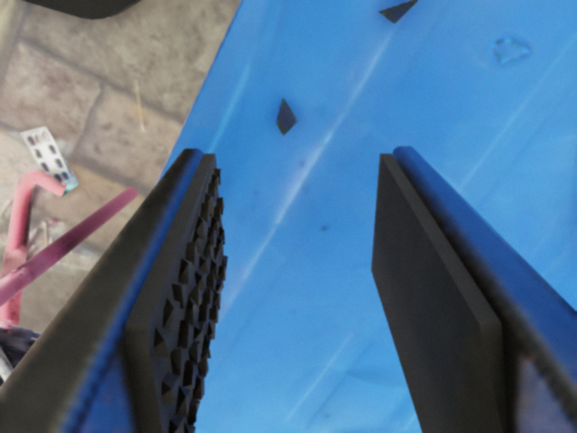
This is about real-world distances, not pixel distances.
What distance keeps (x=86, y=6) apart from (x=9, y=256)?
12.19 inches

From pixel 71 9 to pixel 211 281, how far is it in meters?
0.632

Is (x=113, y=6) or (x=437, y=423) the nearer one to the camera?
(x=437, y=423)

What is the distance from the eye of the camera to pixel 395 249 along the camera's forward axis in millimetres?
75

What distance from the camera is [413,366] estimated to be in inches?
2.58

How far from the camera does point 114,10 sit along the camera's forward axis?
59.5 centimetres

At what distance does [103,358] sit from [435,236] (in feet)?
0.126

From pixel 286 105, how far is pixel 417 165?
9.4 centimetres

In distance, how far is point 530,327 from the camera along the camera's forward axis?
0.041m

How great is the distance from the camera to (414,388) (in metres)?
0.065

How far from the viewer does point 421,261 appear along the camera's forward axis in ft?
0.200

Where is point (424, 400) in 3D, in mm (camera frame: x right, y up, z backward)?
(17, -23, -61)

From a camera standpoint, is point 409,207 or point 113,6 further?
point 113,6

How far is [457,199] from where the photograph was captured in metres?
0.065

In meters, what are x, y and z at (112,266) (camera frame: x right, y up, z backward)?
(-0.018, -0.005, -0.050)

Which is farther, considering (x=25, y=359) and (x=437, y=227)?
(x=437, y=227)

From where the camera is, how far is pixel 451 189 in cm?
6.8
